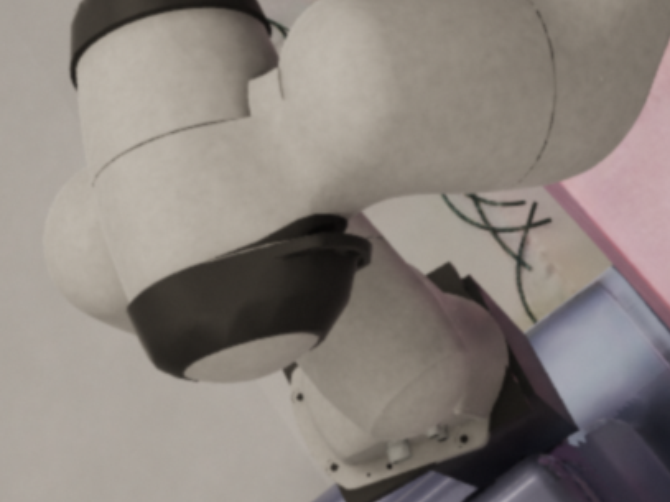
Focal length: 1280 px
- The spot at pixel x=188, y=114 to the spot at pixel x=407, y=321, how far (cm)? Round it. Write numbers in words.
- thirty-three centimetres
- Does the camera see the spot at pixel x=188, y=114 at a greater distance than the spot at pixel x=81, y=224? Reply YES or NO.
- NO
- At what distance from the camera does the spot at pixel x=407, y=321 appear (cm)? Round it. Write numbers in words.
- eighty-nine centimetres
